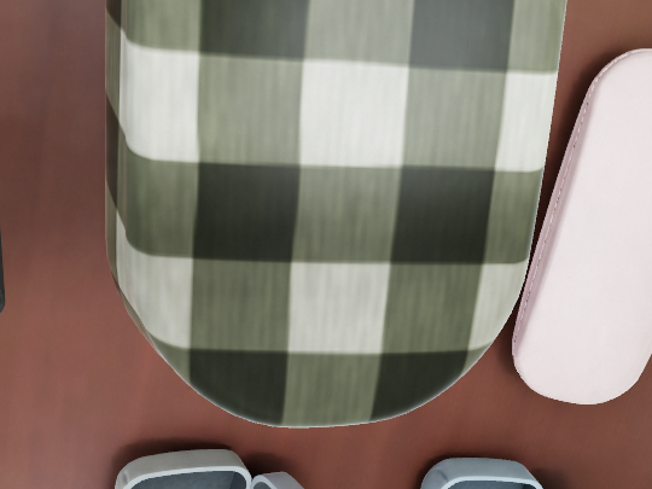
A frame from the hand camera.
**I'm trying to tell which is farther from the camera, point column 347, row 465 or the pink glasses case @ column 624, row 233.**
point column 347, row 465

**I'm trying to tell which is farther from the camera, point column 217, row 12 or point column 640, row 349.**
point column 640, row 349

**I'm trying to tell which is farther from the camera, point column 364, row 457 or point column 327, row 127.**
point column 364, row 457

**I'm trying to tell which is farther from the camera, point column 266, row 231 or point column 153, row 467.**
point column 153, row 467

